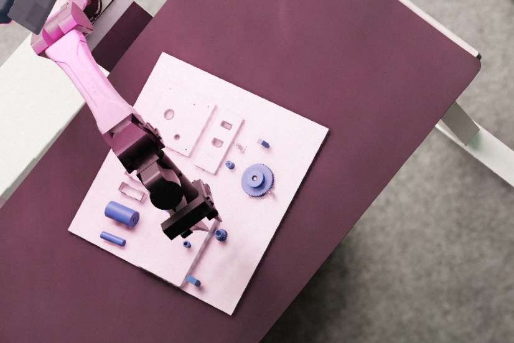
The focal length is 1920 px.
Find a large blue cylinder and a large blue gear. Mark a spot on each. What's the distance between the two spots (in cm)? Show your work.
Large blue cylinder: pixel (127, 218), depth ~ 355.8 cm
Large blue gear: pixel (259, 170), depth ~ 350.6 cm
Offset in the image plane ~ 26.0 cm
Depth offset = 355.8 - 350.6 = 5.2 cm
Straight-line distance = sqrt(offset in the image plane**2 + depth offset**2) = sqrt(26.0**2 + 5.2**2) = 26.5 cm
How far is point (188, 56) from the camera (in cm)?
364.0
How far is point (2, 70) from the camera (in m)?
4.43
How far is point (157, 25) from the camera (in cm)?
367.8
